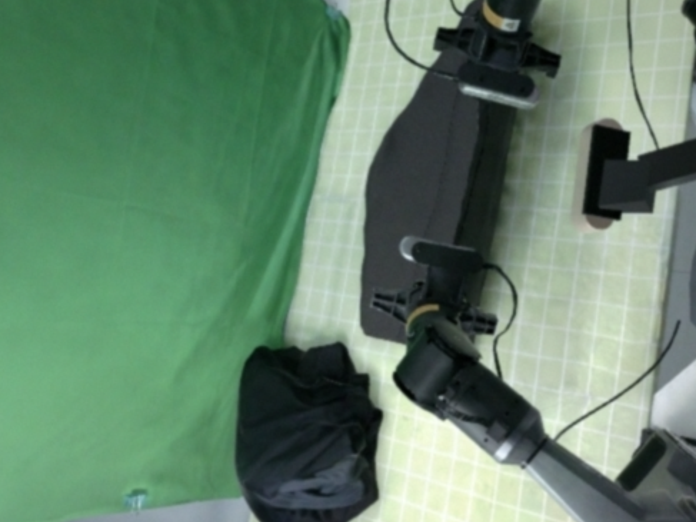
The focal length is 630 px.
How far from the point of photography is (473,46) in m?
0.70

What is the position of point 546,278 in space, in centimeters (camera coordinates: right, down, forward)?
(32.0, 2.7, 100.9)

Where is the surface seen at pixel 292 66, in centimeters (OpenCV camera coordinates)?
(-11.0, -38.4, 124.1)

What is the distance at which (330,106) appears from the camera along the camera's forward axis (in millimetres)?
1308

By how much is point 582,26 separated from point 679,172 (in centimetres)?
70.9

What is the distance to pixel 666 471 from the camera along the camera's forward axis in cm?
70.9

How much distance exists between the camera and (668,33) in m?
0.96

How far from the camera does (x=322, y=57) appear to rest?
1.31m

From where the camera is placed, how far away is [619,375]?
92.7 centimetres

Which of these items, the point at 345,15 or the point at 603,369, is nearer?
the point at 603,369

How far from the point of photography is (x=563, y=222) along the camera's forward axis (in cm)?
100.8

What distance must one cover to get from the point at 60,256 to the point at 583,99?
0.84 metres

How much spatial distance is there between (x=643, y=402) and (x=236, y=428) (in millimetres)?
688

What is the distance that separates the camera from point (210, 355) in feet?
3.75

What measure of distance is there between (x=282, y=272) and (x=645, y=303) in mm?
656

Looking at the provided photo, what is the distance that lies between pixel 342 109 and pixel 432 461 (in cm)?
70.3

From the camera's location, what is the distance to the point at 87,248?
3.038 feet

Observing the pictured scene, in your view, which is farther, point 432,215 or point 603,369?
point 432,215

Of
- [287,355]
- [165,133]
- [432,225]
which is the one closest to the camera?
[165,133]

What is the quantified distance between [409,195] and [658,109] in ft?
1.43

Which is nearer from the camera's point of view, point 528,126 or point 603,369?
point 603,369

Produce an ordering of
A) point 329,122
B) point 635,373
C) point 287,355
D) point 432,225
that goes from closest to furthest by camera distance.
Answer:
point 635,373 < point 432,225 < point 287,355 < point 329,122

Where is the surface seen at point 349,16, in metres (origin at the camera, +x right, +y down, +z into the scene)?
(0.003, -0.520, 1.328)
